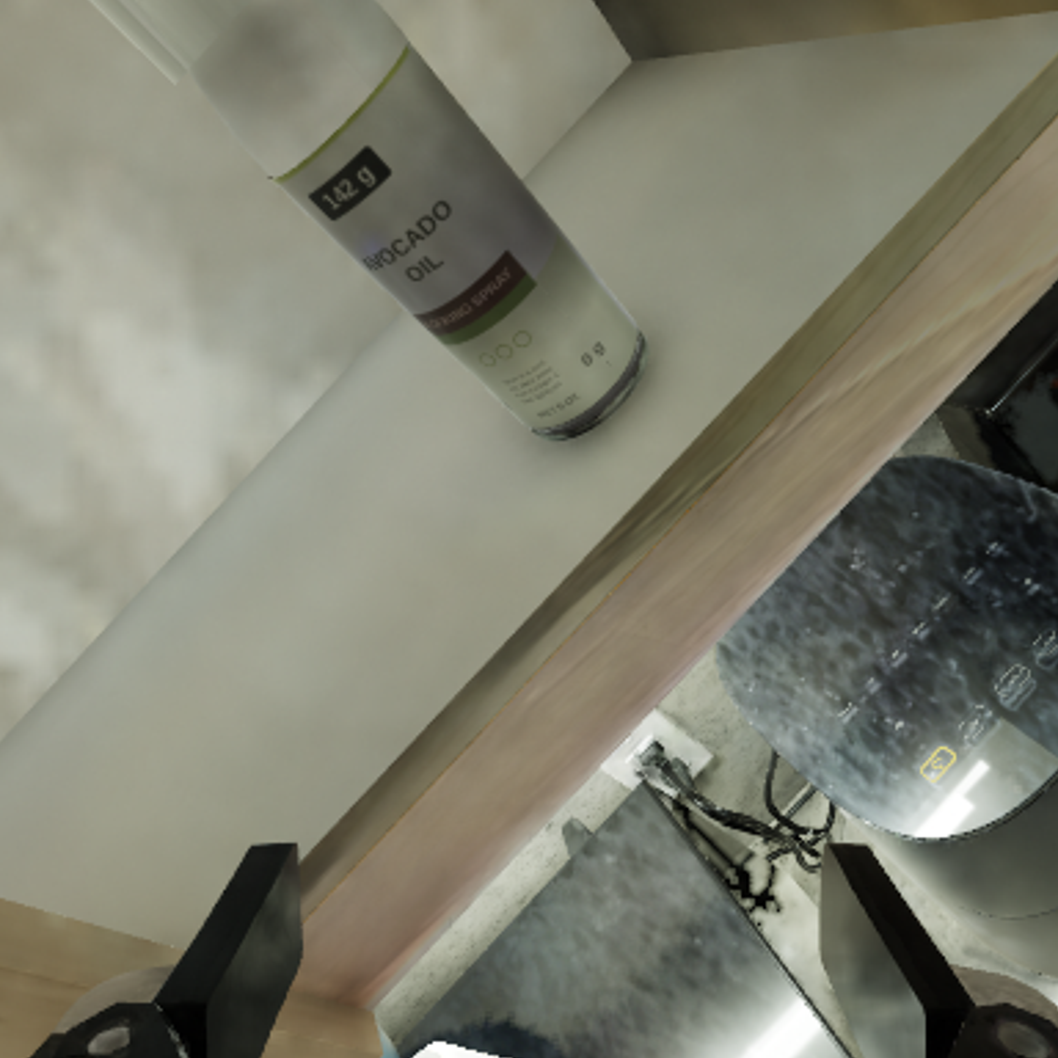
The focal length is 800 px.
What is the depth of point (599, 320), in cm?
25.5
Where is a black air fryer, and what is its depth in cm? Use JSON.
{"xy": [1007, 599], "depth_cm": 51.6}
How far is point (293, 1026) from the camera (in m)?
0.242
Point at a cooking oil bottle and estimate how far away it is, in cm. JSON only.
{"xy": [439, 238], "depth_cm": 22.2}
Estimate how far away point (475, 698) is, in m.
0.238
